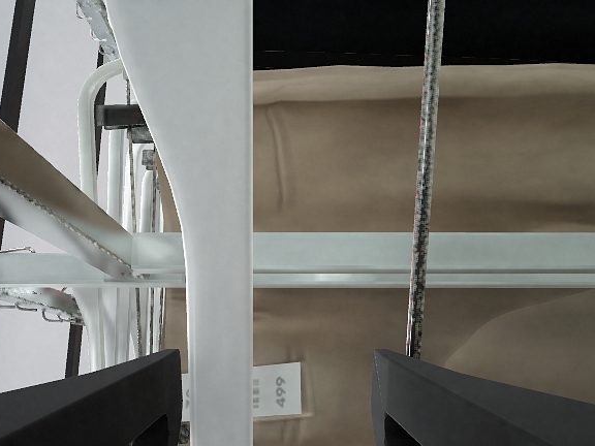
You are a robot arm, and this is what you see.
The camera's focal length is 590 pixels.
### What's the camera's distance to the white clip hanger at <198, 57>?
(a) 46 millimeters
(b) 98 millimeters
(b) 98 millimeters

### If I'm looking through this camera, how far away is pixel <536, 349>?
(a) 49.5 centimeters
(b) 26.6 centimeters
(a) 49.5 centimeters

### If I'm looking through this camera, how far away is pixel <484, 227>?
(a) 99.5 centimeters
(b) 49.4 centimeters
(b) 49.4 centimeters

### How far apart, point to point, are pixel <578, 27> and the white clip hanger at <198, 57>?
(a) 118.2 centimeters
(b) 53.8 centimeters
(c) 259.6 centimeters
(b) 53.8 centimeters

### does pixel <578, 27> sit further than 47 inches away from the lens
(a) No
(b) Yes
(a) No

